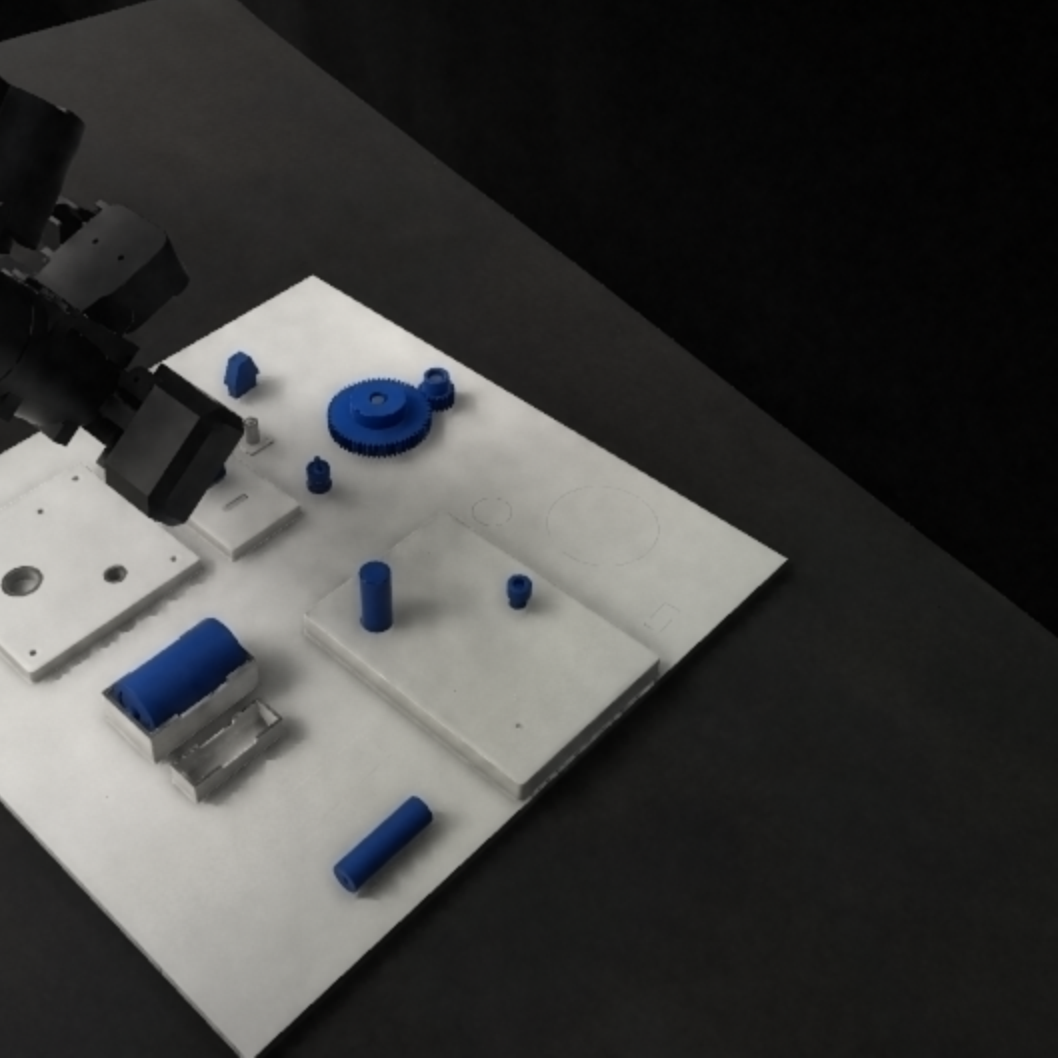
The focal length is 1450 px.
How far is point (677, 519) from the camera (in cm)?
80.9
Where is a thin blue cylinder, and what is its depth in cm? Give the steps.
Position in the image: (359, 871)
Edges: (340, 883), (425, 804)
Apparent size = sqrt((425 - 340)^2 + (883 - 804)^2) = 116 px
Physical size ≈ 5.2 cm
Depth = focal length * physical size / apparent size = 1450 * 5.2 / 116 = 65.0 cm
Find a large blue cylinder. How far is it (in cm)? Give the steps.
Position in the image: (207, 649)
Edges: (130, 712), (235, 637)
Apparent size = sqrt((235 - 130)^2 + (712 - 637)^2) = 129 px
Physical size ≈ 6.1 cm
Depth = focal length * physical size / apparent size = 1450 * 6.1 / 129 = 68.6 cm
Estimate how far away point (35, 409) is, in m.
0.68
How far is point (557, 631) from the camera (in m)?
0.73
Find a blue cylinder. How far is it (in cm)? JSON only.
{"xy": [379, 617], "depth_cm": 72.6}
